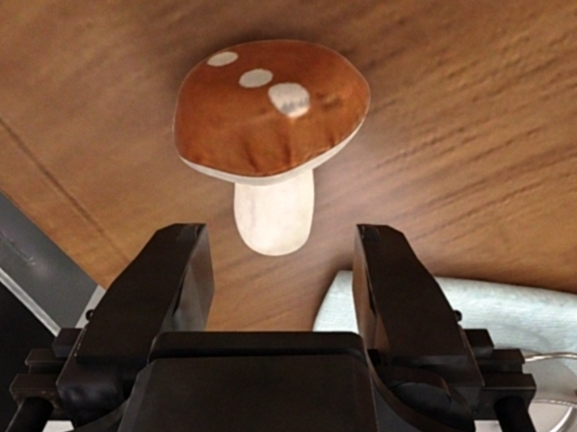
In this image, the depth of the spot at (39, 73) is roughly 6 in.
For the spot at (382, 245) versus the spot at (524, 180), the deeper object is the spot at (524, 180).
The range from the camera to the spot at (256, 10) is 6 in.
